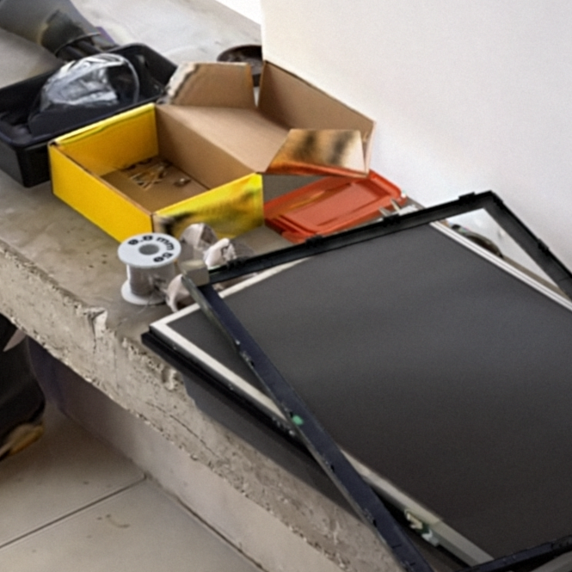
The distance from the camera to the solder wire spool located at (156, 259) is 2.7 metres.
The distance from the camera to the open cardboard box located at (135, 162) is 2.9 metres.
The distance from pixel (472, 556) to the open cardboard box located at (135, 162) is 0.8 metres.
From the lens, pixel (24, 385) is about 3.5 metres away.
From the lens, pixel (463, 411) is about 2.4 metres away.
